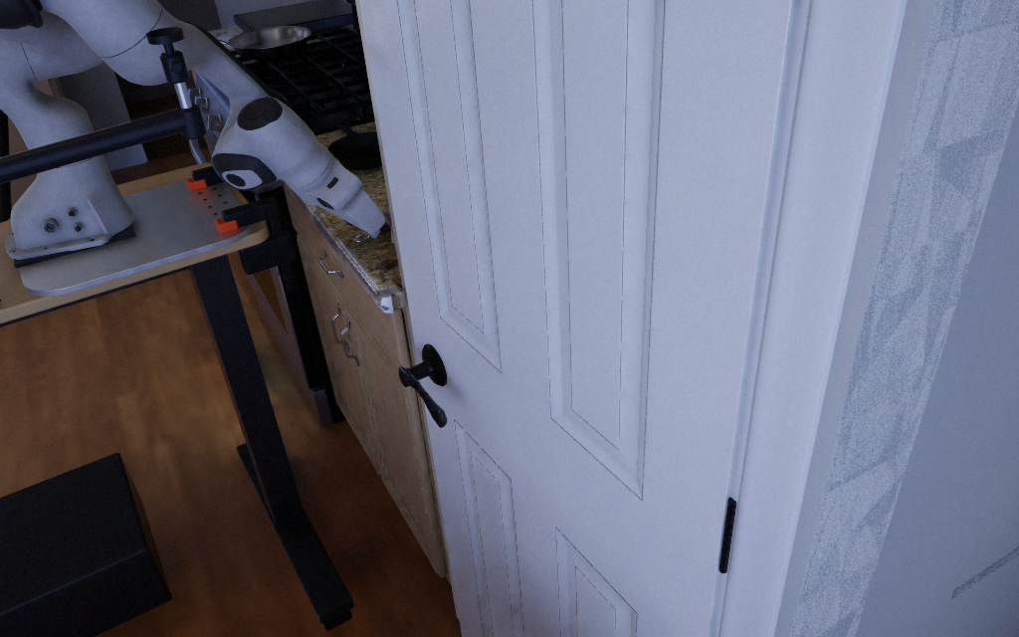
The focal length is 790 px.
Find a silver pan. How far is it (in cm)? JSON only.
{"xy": [255, 47], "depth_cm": 241.0}
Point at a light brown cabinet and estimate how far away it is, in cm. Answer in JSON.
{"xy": [391, 414], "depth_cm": 167.1}
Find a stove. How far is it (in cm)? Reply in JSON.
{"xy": [266, 67], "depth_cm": 231.3}
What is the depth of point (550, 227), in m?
0.750
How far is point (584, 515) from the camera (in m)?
0.909
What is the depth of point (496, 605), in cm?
134.3
